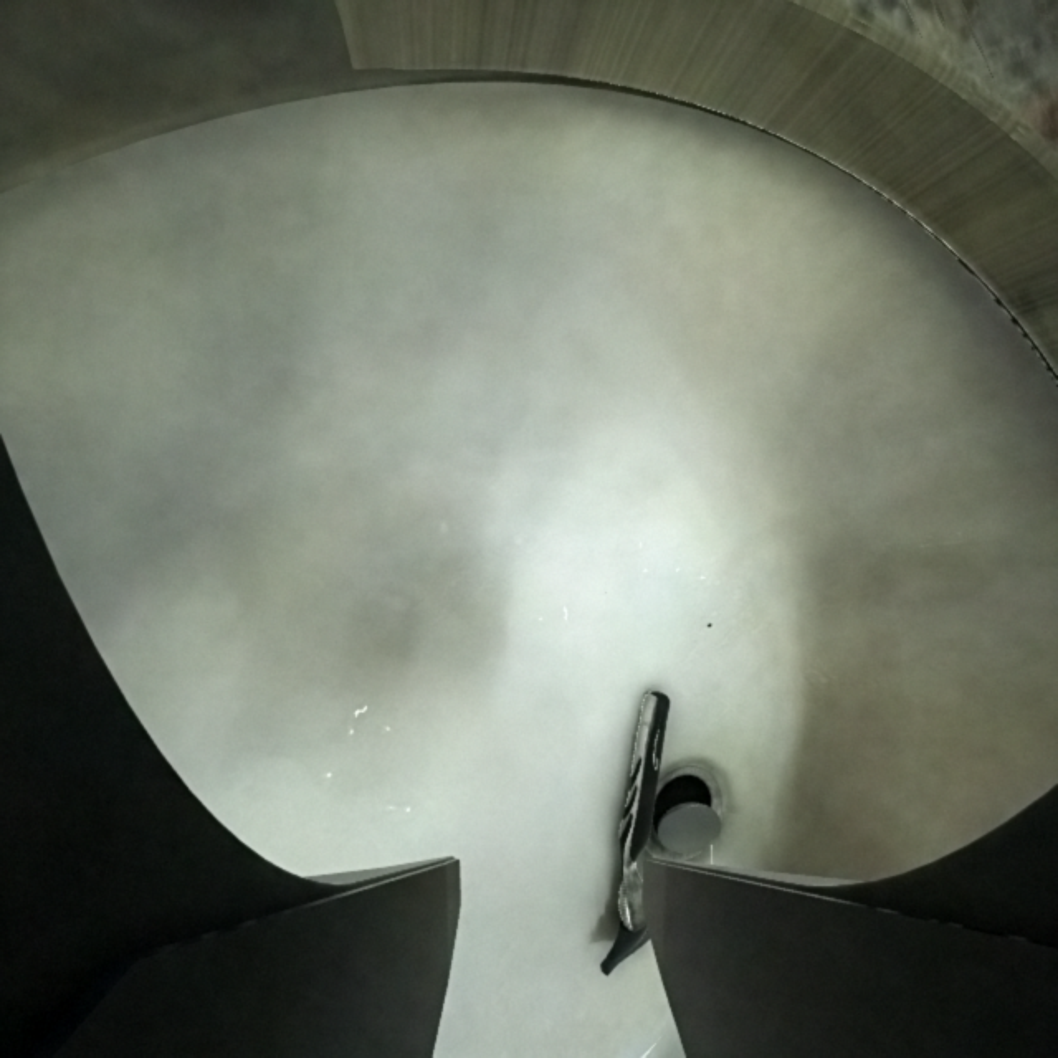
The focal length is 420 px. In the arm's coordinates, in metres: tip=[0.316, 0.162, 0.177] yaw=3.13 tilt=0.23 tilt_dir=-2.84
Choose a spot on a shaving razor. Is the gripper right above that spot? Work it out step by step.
Shaving razor: at (647, 772)
Where the gripper would land: (490, 685)
Gap right in the image ~ 0.079 m
Gap up in the image ~ -0.050 m
Image right, in the arm's axes = (cos(yaw), sin(yaw)) = (cos(3.13), sin(3.13)) = (-1.000, 0.012)
Image up, in the arm's axes = (-sin(yaw), cos(yaw)) = (-0.012, -1.000)
Move = gap right * image right + gap up * image up = 0.079 * (-1.000, 0.012) + (-0.050) * (-0.012, -1.000) = (-0.078, 0.051) m
Goal = tip + move = (0.316, 0.162) + (-0.078, 0.051) = (0.238, 0.213) m
Length of the move = sqrt((-0.078)**2 + 0.051**2) = 0.093 m
Lined up (within 0.02 m)? 0.093 >= 0.02, so no
